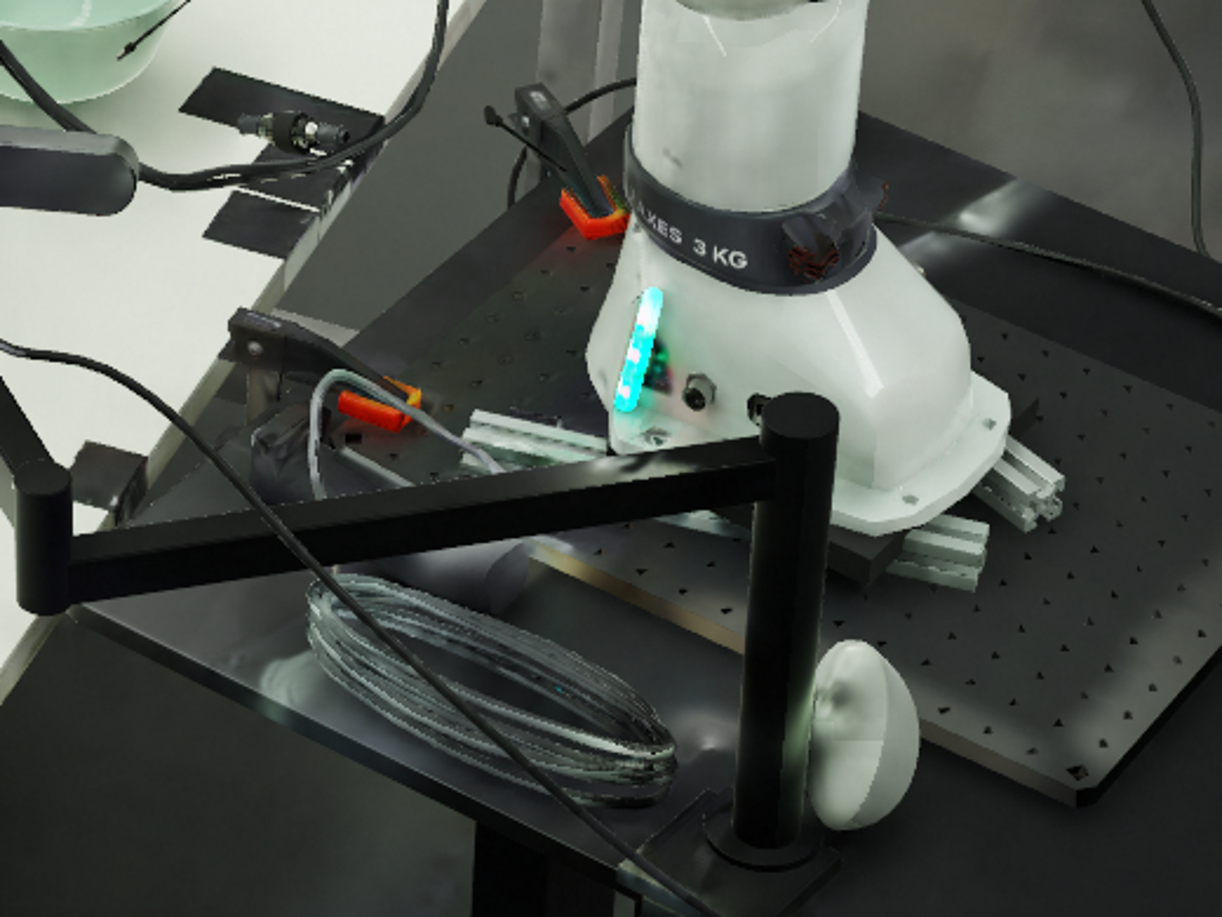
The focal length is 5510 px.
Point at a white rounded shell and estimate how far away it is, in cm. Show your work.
Location: (863, 786)
Opposite edges: (856, 827), (873, 646)
Size in pixels = √((873 − 856)² + (827 − 646)²) = 182 px
Physical size ≈ 8.6 cm
Distance = focal length × physical size / size in pixels = 5510 × 8.6 / 182 = 260.4 cm
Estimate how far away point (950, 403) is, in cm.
277.6
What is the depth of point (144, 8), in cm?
315.8
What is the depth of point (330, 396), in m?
2.87
